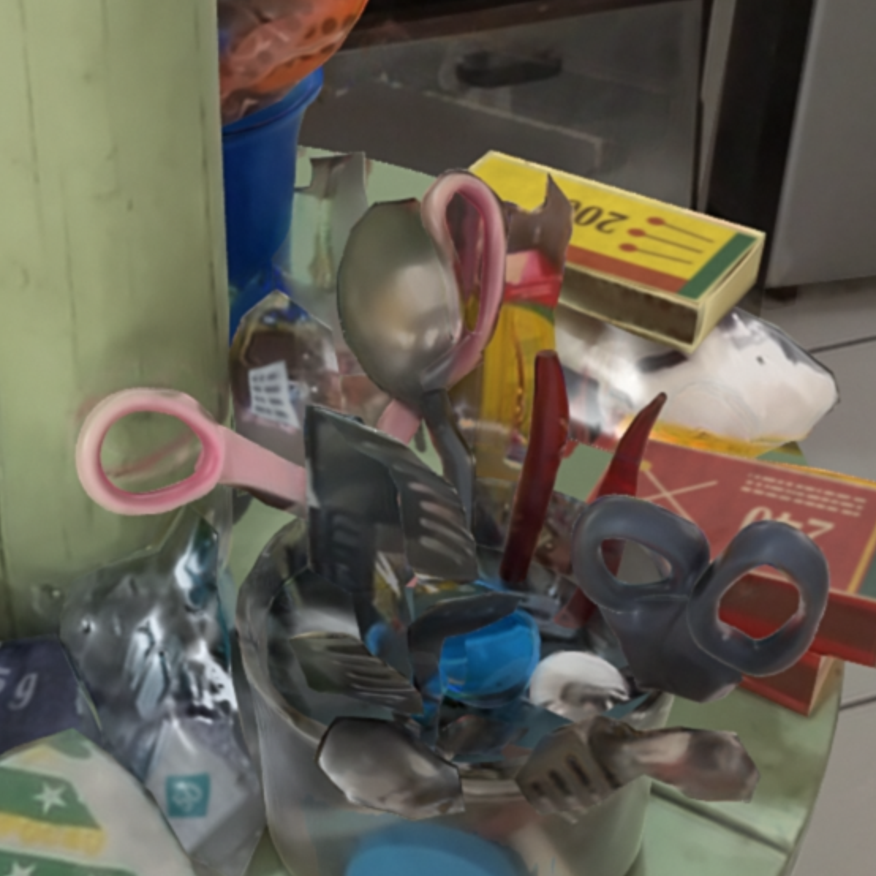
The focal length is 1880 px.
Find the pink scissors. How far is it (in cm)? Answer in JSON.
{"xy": [236, 459], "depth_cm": 56.2}
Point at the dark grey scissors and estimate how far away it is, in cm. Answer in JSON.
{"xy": [671, 649], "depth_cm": 49.7}
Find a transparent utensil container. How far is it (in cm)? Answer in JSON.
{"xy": [367, 875], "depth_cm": 54.2}
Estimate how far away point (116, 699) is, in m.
0.574
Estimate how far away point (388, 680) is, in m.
0.461
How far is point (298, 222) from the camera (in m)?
0.765
